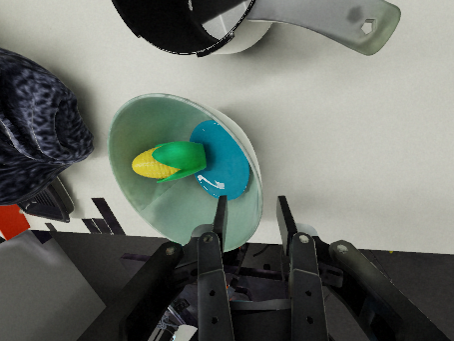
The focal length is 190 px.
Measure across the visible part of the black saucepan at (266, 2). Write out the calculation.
True span ≈ 16.9 cm
Opposite edges: (112, 2), (389, 2)
Apparent span = 389 - 112 = 277 px
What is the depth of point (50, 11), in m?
0.26
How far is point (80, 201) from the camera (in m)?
0.44
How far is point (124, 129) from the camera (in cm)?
18.5
